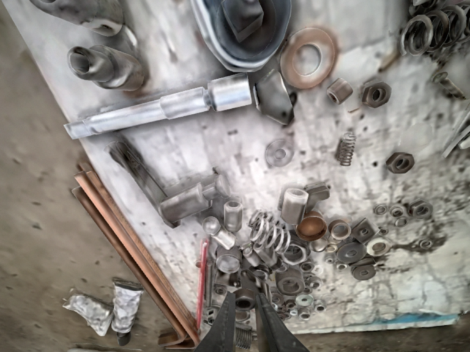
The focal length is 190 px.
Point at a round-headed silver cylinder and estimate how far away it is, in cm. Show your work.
Position in the image: (217, 231)
Endpoints: (204, 219), (233, 247)
Span in pixels = sqrt((233 - 204)^2 + (247 - 219)^2) = 40 px
Real span: about 3.4 cm
Depth = focal length * real span / span in pixels = 190 * 3.4 / 40 = 16.1 cm
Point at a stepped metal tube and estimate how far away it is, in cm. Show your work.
Position in the image: (124, 70)
Endpoints: (98, 86), (112, 48)
Span in pixels = sqrt((112 - 98)^2 + (86 - 48)^2) = 40 px
Real span: about 2.1 cm
Depth = focal length * real span / span in pixels = 190 * 2.1 / 40 = 10.0 cm
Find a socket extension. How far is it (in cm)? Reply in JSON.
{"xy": [234, 85], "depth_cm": 10.3}
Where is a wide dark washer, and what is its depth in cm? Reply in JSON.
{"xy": [343, 251], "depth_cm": 16.2}
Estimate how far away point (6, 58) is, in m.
0.123
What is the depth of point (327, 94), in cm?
11.7
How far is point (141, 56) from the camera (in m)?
0.117
